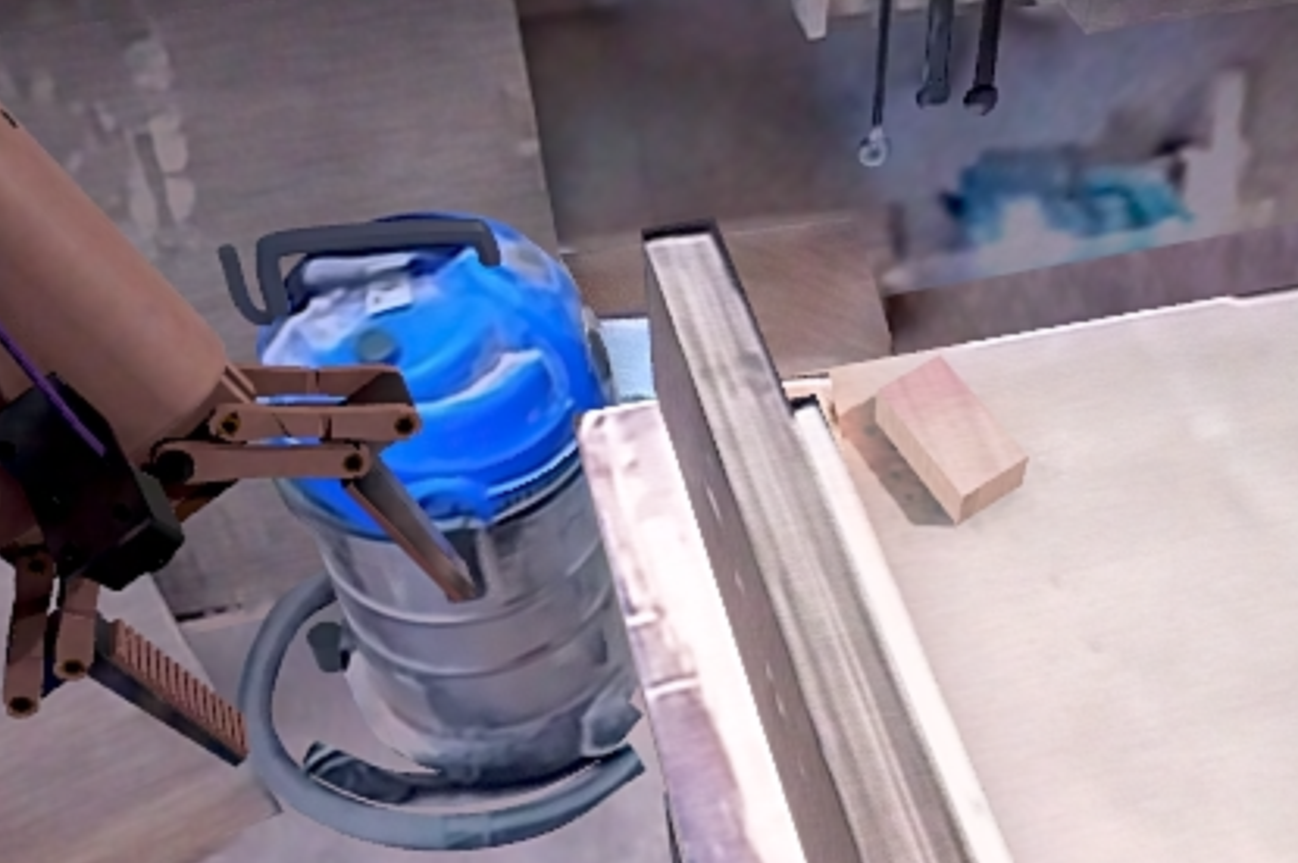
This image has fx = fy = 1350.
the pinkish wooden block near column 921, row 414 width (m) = 0.049
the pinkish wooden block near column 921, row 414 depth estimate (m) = 0.723
